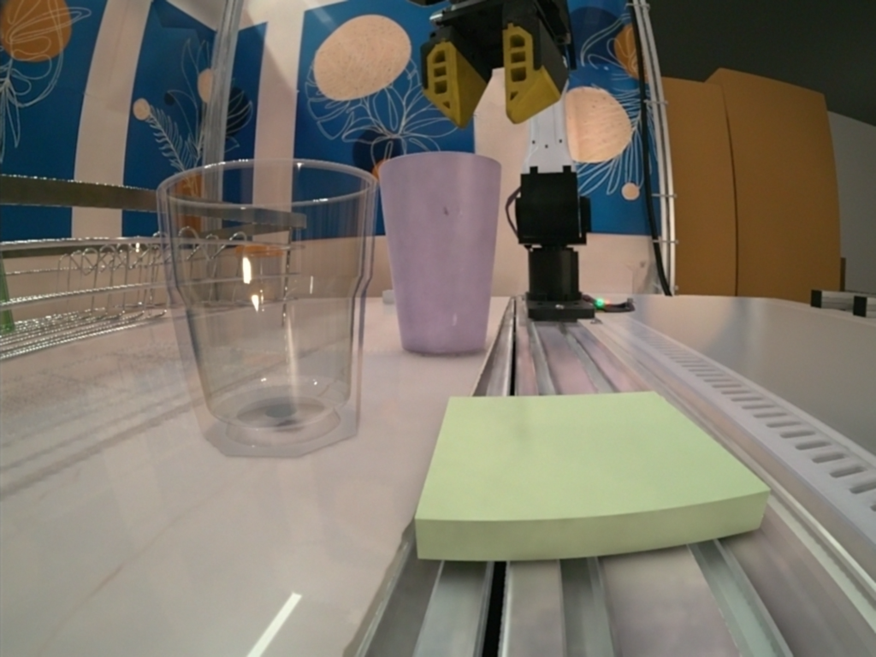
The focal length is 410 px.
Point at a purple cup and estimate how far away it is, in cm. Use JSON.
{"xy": [419, 216], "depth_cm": 24.8}
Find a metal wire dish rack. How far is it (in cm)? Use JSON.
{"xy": [16, 246], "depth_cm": 11.7}
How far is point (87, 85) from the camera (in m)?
0.483
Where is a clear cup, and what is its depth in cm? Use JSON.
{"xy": [299, 331], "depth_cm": 11.8}
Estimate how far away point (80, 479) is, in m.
0.091
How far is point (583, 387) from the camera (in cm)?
19.1
